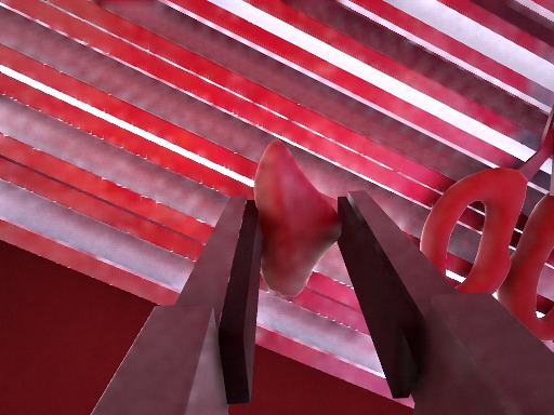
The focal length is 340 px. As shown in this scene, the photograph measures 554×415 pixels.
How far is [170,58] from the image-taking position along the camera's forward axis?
11.5 cm

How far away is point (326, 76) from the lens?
0.394 ft

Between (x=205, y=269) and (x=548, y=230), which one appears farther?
(x=548, y=230)

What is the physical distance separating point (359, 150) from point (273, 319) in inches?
2.87

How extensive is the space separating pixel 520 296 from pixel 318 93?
0.105 metres

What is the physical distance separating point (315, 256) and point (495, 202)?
0.082 meters

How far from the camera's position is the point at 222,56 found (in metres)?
0.129

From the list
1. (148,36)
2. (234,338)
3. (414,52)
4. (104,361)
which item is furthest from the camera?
(104,361)

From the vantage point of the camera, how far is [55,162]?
112 mm

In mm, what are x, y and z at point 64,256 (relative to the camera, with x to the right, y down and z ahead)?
(-71, 16, 112)

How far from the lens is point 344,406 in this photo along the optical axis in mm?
175

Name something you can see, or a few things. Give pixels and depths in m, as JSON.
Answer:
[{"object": "striped slab", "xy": [359, 121], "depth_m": 0.135}, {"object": "garlic clove", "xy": [289, 230], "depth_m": 0.072}]

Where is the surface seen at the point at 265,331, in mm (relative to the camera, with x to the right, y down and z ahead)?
(-4, 44, 119)

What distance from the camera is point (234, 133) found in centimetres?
13.0

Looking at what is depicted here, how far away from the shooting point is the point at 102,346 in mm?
162

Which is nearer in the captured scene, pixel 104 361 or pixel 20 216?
pixel 20 216

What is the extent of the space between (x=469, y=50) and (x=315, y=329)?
0.125m

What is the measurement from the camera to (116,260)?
0.415 ft
